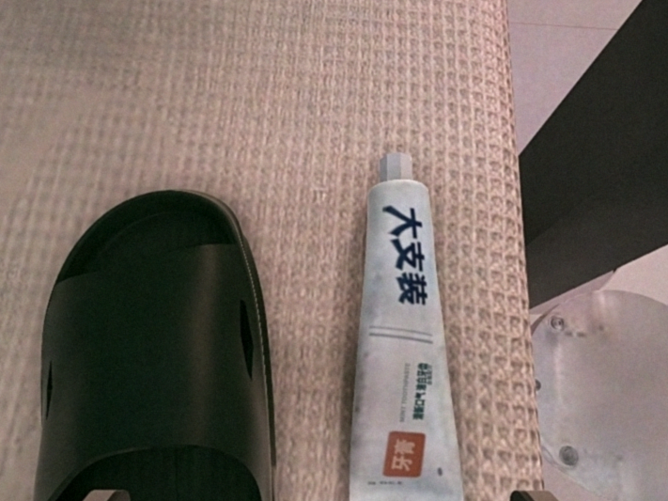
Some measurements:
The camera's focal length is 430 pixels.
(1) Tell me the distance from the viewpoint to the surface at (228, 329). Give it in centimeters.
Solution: 18.3 centimetres
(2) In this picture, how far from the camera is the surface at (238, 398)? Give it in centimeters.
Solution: 16.4 centimetres
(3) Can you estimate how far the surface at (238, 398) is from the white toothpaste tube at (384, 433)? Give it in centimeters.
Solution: 7.6 centimetres
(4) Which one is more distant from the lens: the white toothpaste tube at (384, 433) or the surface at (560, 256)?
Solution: the surface at (560, 256)
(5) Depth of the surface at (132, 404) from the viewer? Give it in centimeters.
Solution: 14.7 centimetres
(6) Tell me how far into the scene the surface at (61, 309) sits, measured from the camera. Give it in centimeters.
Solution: 19.4 centimetres
